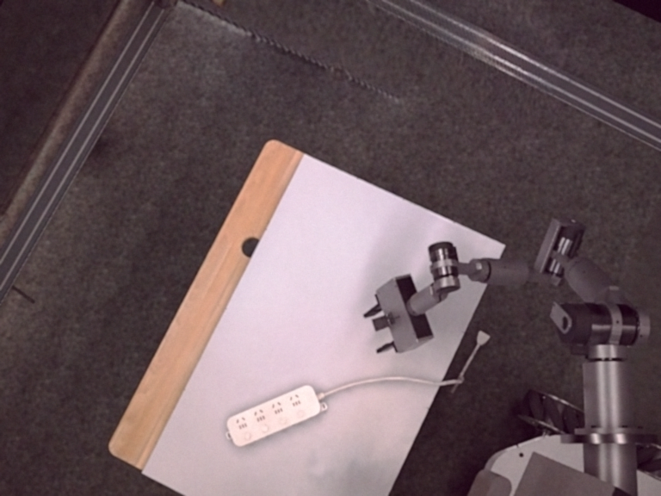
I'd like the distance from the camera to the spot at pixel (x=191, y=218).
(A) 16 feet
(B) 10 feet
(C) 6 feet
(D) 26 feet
(B) 10 feet
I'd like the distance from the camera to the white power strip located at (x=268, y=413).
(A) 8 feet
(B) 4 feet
(A) 8 feet
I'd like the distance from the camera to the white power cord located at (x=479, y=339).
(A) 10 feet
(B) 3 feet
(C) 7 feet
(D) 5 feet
(A) 10 feet
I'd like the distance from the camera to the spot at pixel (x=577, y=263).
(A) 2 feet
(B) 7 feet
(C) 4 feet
(B) 7 feet
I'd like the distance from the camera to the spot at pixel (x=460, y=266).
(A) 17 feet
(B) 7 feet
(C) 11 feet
(B) 7 feet
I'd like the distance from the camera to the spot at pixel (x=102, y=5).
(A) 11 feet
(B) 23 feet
(A) 11 feet
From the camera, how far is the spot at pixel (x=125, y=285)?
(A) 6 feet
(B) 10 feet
(B) 10 feet
